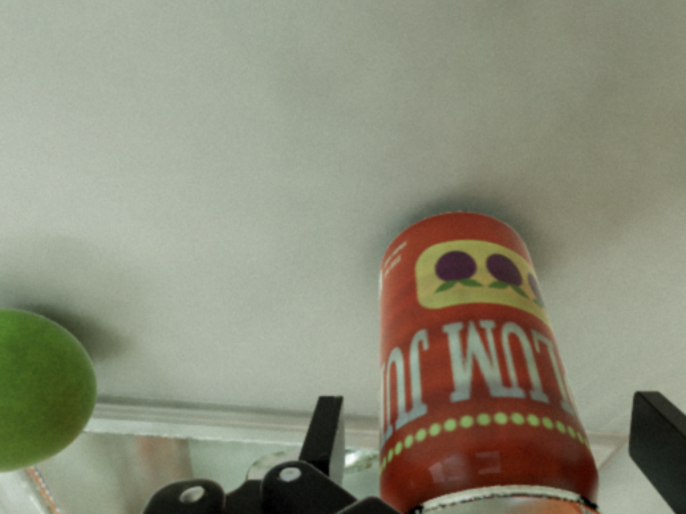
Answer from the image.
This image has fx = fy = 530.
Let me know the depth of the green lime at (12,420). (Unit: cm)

approximately 19.4cm

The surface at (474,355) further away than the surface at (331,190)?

no

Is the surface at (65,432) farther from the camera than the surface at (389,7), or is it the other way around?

the surface at (65,432)

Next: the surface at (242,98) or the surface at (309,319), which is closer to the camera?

the surface at (242,98)

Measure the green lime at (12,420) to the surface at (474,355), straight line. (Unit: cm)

approximately 16.0cm

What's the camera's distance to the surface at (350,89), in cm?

approximately 16.1cm

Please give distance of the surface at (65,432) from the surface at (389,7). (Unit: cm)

approximately 18.7cm

